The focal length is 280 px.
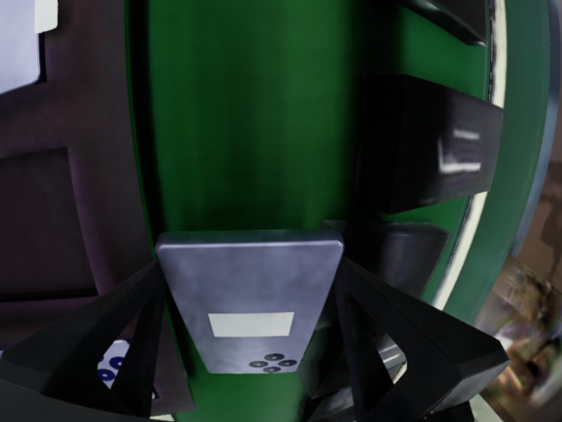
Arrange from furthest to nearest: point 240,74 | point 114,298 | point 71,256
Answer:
1. point 240,74
2. point 71,256
3. point 114,298

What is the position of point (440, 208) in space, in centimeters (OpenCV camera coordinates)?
(17.9, -0.6, 28.0)

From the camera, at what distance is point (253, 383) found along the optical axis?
25.9cm

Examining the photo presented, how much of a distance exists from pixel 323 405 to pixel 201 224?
306 millimetres

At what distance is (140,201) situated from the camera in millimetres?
107

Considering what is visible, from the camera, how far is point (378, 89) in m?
0.16

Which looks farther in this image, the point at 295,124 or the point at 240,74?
the point at 295,124

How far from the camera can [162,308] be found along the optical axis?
0.10 m

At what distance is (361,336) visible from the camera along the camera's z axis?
9.7cm

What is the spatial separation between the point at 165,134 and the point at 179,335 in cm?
14.8

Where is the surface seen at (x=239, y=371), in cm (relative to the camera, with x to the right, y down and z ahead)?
(-3.1, 12.9, 19.6)

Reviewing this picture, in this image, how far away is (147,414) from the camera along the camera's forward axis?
0.07m

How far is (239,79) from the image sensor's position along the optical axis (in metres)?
0.14

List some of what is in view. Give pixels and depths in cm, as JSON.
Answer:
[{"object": "black box", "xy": [418, 150], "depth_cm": 16.3}]

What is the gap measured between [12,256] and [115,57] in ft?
0.36

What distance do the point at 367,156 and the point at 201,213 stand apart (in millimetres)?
115

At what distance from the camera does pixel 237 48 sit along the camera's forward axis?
0.431 feet

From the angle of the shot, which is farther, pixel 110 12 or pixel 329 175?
pixel 329 175
